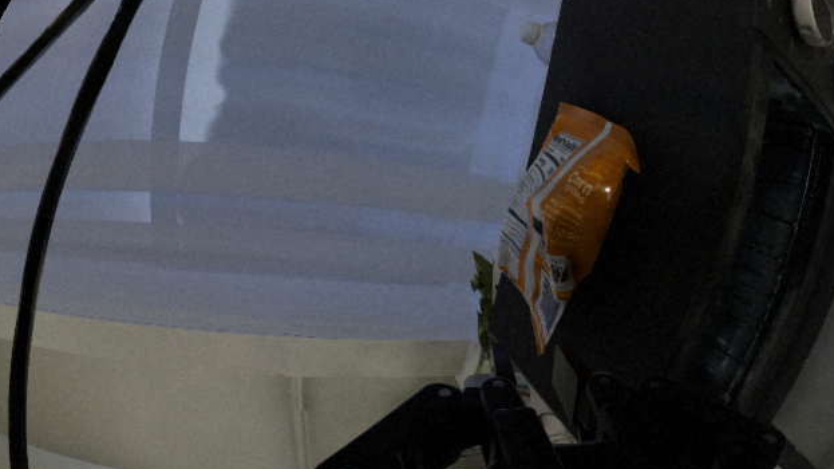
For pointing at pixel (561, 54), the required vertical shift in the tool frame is up.
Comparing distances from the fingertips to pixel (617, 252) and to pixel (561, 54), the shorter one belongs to pixel (617, 252).
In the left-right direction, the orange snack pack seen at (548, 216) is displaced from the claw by 1.8 cm to the right.
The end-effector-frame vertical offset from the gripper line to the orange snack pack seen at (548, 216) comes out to 6.4 cm up.
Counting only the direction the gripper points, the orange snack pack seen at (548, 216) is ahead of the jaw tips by 5.0 cm.
